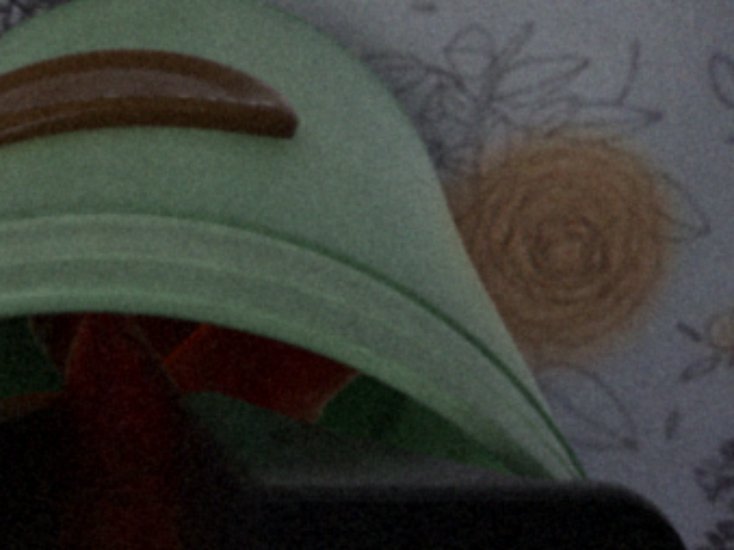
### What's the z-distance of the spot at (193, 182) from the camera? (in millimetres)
around 145 millimetres

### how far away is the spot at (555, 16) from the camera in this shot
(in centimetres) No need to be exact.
around 27 centimetres

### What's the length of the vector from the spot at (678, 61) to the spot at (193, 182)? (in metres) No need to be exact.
around 0.15 metres

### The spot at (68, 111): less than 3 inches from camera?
no

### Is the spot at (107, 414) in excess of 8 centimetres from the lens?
yes

